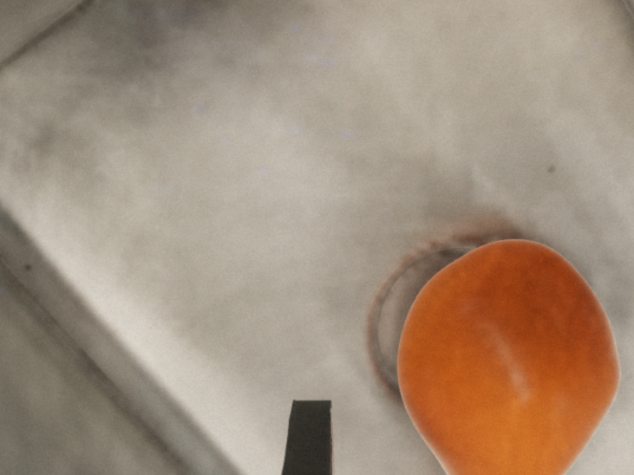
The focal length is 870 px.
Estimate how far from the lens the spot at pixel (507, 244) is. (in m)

0.178 m.

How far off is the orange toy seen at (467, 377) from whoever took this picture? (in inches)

6.8 in.

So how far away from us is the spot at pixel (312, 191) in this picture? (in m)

0.184 m.

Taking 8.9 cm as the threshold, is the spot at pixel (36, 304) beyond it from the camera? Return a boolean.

True

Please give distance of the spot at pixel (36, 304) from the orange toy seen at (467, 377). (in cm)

8.9 cm.

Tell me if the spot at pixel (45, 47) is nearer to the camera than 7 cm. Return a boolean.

False

